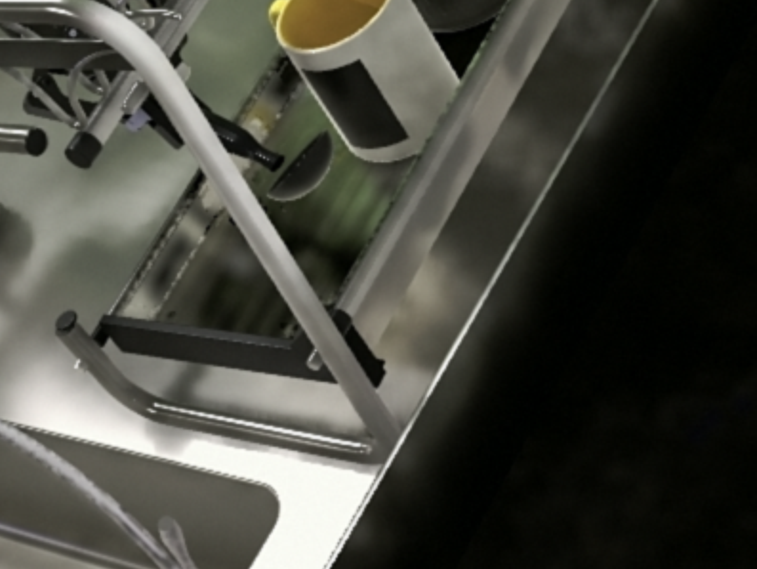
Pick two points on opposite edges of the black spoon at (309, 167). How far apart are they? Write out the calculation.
Real span ~ 4.9 cm
Edge pixels: (277, 200), (333, 144)
Apparent span = sqrt((333 - 277)**2 + (200 - 144)**2) = 79 px
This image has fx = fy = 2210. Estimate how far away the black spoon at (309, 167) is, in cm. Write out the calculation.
Depth = focal length * real span / apparent span = 2210 * 4.9 / 79 = 137.1 cm
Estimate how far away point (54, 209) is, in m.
1.639
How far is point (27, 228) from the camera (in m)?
1.640
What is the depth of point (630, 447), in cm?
223.8
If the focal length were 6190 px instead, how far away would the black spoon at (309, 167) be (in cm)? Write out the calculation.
Depth = focal length * real span / apparent span = 6190 * 4.9 / 79 = 383.9 cm
